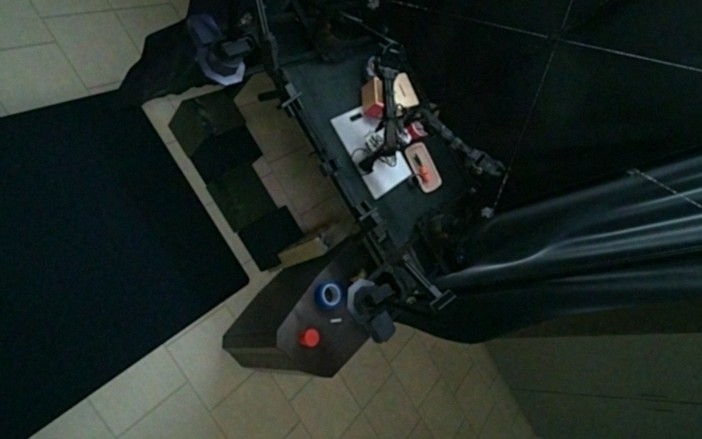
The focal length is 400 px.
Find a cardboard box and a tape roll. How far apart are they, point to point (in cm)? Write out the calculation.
Cardboard box: at (306, 243), depth ≈ 173.1 cm
Tape roll: at (336, 289), depth ≈ 159.0 cm
Offset across the image ≈ 21.9 cm
Depth offset = 173.1 - 159.0 = 14.1 cm
Straight-line distance = sqrt(offset across the image^2 + depth offset^2) = sqrt(21.9^2 + 14.1^2) = 26.0 cm
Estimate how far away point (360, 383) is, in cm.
224.9
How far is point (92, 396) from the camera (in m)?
1.518
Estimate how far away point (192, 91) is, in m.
2.085
